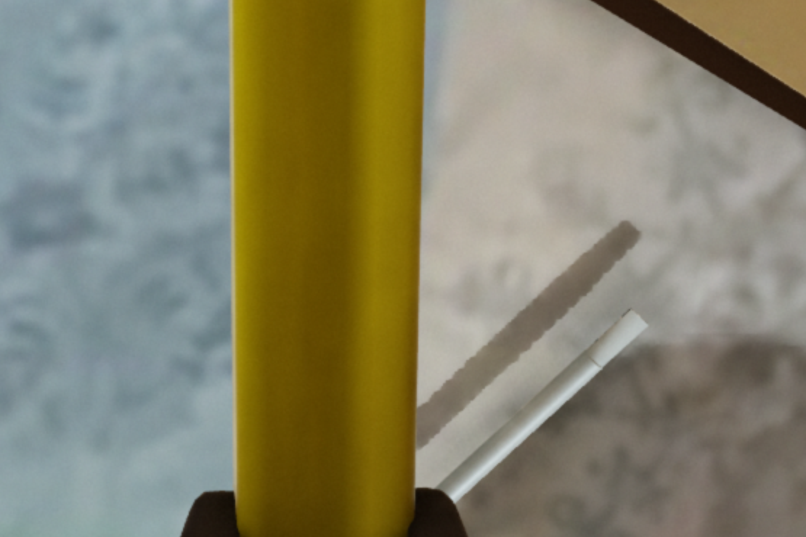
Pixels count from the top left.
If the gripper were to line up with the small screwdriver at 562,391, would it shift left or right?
right
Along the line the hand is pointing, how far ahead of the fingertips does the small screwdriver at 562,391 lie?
5.6 centimetres
